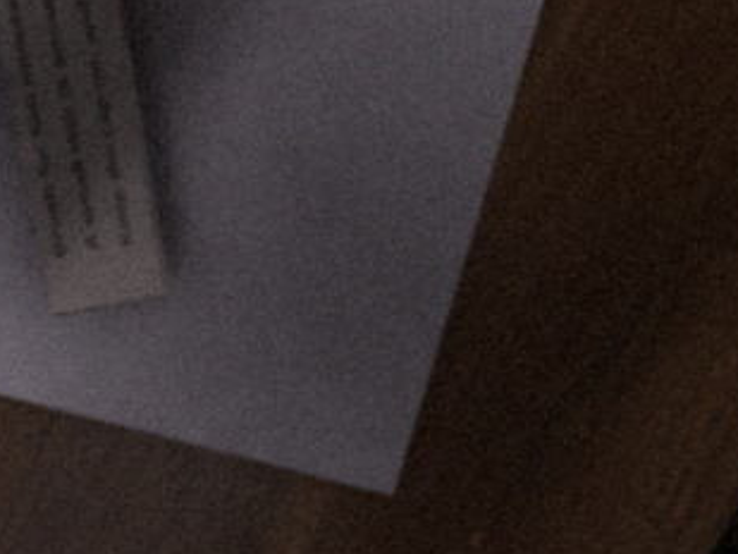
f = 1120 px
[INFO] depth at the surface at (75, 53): 259 mm
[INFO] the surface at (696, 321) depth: 327 mm
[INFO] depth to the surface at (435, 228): 310 mm
